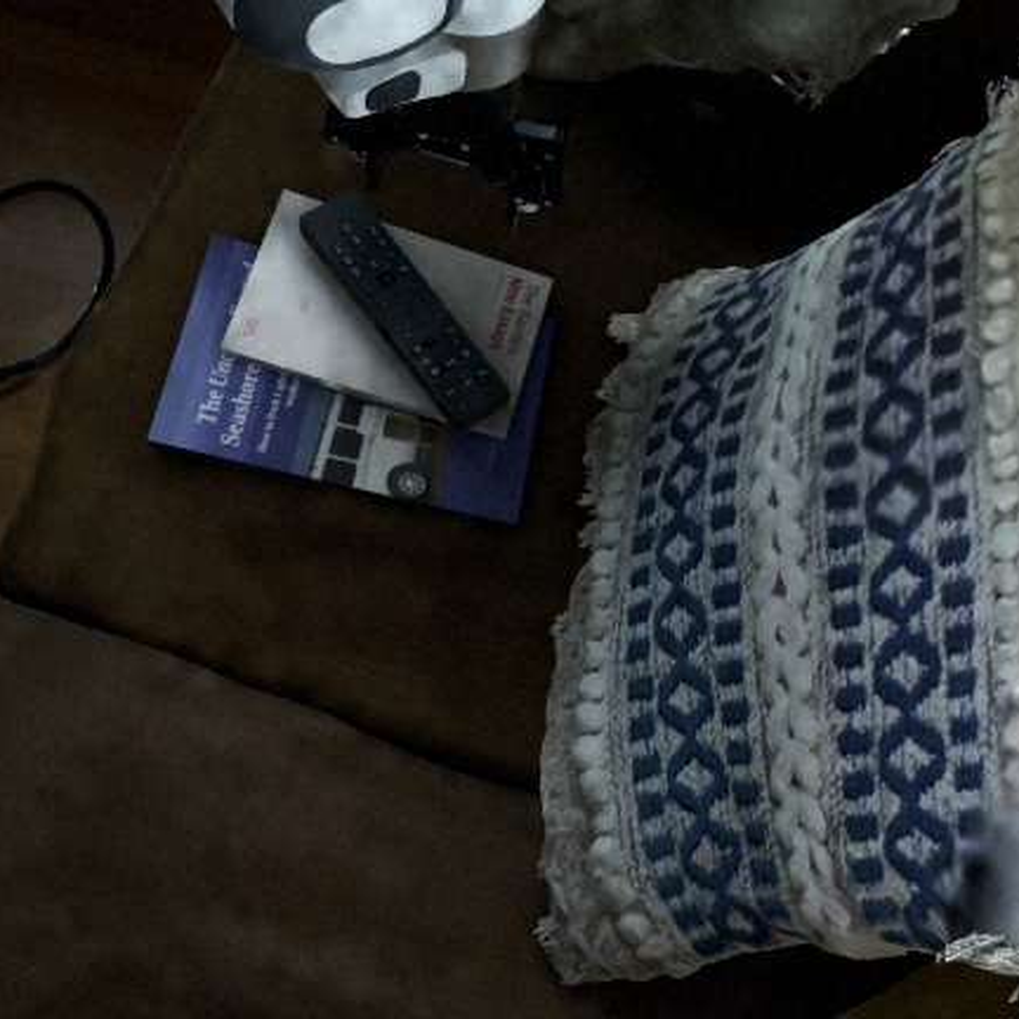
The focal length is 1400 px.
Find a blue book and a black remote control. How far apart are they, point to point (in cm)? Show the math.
Blue book: at (307, 435), depth ≈ 88.0 cm
Black remote control: at (465, 376), depth ≈ 89.5 cm
Gap in the image plane ≈ 10.5 cm
Depth gap = 89.5 - 88.0 = 1.5 cm
Distance = √(gap in the image plane² + depth gap²) = √(10.5² + 1.5²) = 10.6 cm
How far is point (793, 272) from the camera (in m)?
0.820
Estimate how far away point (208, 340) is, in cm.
88.5
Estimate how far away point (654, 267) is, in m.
1.005
